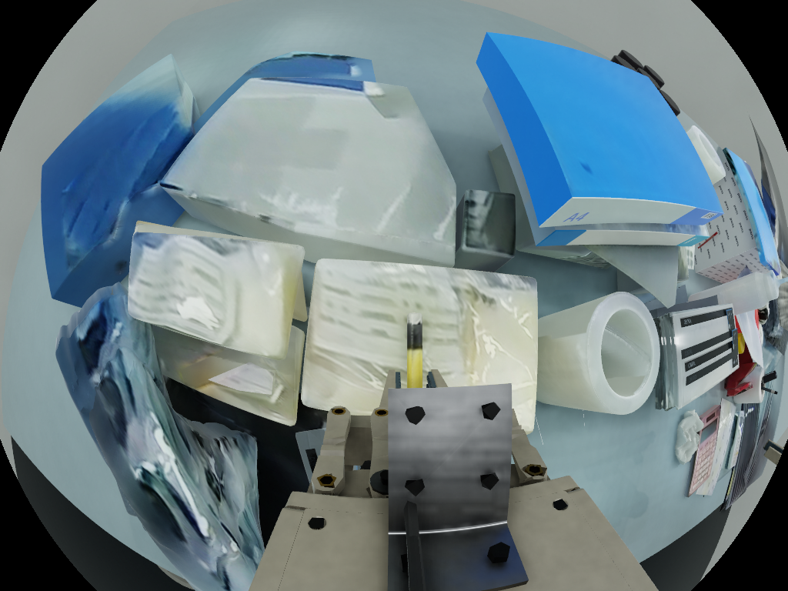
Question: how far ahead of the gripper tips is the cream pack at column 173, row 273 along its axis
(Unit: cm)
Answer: 0.6 cm

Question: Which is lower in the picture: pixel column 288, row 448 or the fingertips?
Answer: pixel column 288, row 448

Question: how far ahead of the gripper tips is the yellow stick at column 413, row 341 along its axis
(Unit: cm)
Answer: 2.0 cm

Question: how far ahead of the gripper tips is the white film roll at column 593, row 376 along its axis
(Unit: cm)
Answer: 0.7 cm

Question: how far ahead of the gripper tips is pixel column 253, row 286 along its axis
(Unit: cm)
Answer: 2.2 cm

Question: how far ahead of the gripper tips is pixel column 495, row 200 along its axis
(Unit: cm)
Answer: 9.6 cm

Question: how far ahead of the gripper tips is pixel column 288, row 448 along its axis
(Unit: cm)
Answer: 7.5 cm

